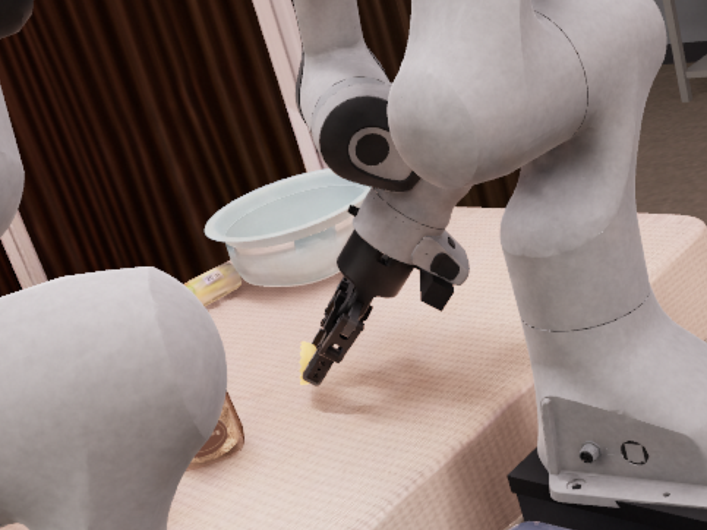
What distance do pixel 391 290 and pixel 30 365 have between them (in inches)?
27.16

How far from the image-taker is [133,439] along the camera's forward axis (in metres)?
0.548

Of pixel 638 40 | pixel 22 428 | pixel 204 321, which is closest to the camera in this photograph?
pixel 22 428

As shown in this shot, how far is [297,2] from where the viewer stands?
3.762 ft

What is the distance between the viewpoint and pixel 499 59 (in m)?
0.807

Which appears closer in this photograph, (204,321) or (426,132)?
(204,321)

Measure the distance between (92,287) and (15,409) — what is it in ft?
0.225

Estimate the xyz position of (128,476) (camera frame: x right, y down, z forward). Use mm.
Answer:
(-108, 101, 556)

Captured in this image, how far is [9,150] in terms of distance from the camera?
0.613 metres

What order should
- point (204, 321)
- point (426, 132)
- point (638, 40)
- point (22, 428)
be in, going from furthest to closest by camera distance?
point (638, 40)
point (426, 132)
point (204, 321)
point (22, 428)

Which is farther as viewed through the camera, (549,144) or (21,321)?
(549,144)

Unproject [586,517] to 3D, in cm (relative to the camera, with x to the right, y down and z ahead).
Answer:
(19.8, 21.5, 97.4)

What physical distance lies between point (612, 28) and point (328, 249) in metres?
0.750

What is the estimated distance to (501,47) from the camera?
2.651ft

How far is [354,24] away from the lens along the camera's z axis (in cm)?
117.2

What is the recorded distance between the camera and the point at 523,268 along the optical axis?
2.992 feet

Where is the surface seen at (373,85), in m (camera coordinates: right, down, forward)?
(0.020, -0.172, 1.116)

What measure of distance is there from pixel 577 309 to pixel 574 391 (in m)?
0.071

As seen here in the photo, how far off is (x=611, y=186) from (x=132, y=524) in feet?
1.571

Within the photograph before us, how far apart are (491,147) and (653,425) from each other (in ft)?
0.858

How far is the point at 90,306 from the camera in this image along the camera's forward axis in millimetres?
552

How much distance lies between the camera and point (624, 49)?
0.869 m
